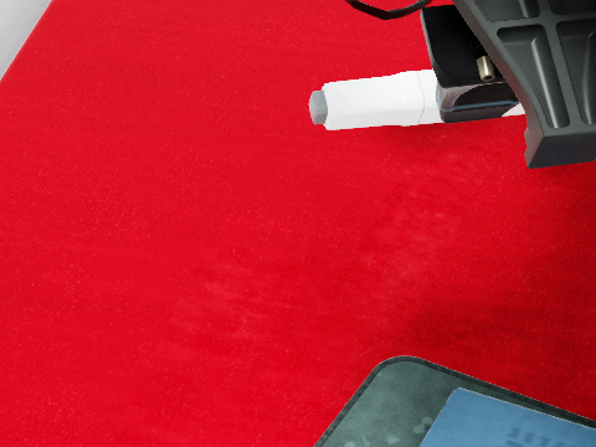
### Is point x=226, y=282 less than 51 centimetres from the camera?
No

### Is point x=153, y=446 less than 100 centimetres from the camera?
Yes

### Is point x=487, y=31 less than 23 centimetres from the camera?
No

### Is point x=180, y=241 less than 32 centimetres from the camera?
No

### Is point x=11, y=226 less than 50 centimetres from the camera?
No

